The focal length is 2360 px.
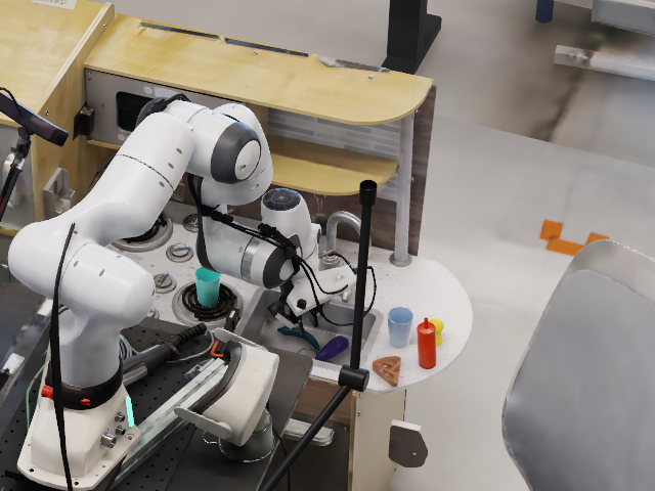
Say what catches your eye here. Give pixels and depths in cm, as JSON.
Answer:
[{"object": "brown pie slice", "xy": [391, 367], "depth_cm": 433.4}, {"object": "faucet", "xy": [352, 222], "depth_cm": 437.8}, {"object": "red sauce bottle", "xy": [427, 341], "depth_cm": 431.2}, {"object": "blue cup", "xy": [399, 316], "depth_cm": 439.8}, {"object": "turquoise cup", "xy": [207, 280], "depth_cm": 445.7}]

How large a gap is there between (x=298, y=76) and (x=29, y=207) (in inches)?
21.50

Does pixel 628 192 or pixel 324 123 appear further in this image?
pixel 628 192

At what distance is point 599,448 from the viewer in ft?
13.08

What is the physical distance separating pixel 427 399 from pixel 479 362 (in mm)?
169

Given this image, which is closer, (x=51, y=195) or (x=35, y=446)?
(x=35, y=446)

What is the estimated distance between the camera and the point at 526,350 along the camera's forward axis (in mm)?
4022

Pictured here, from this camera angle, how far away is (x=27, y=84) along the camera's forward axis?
4.25 meters

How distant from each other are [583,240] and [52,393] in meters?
2.02

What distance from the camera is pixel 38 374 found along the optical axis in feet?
13.29

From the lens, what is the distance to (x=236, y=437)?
12.661ft

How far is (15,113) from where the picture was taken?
157.31 inches

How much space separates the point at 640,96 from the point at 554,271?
2.396 ft

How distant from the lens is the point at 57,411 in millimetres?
3724

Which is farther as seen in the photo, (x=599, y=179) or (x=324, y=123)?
(x=599, y=179)

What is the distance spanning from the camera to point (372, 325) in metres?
4.48

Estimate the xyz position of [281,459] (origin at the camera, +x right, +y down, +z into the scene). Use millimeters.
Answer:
(-87, 410, 4511)

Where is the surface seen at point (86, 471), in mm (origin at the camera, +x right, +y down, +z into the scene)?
(-391, 366, 3833)
